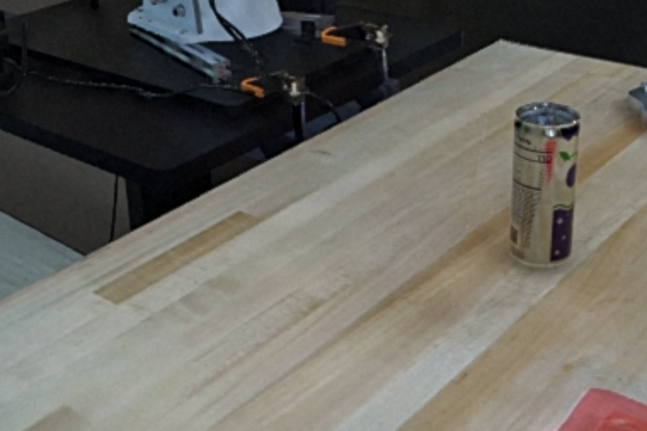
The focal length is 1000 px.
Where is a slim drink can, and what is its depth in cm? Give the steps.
Pixel: (535, 193)
Endpoints: (537, 267), (548, 102)
Size in the image = √((548 - 537)² + (267 - 102)²) = 165 px
Real size ≈ 14.1 cm
Depth = focal length × real size / size in the image = 1000 × 14.1 / 165 = 85.5 cm
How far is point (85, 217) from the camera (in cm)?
258.5
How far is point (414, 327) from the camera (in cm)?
79.0
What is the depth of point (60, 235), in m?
2.499
